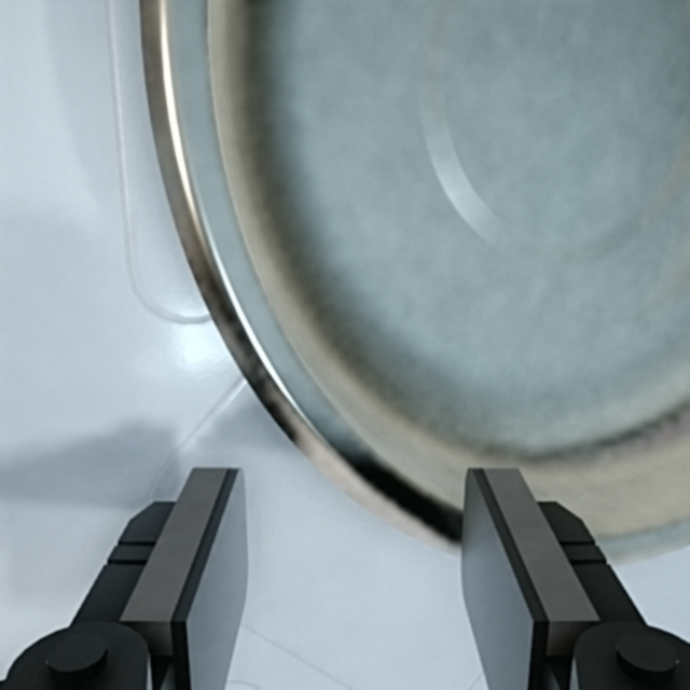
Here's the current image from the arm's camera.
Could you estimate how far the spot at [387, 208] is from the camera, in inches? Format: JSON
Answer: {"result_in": 5.1}
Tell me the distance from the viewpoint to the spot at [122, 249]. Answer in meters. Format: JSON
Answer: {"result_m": 0.116}
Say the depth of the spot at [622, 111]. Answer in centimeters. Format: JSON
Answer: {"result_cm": 14.5}
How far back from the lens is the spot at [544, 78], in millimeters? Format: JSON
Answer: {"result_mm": 136}
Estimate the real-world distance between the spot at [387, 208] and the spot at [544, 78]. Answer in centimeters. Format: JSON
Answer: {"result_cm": 3.9}
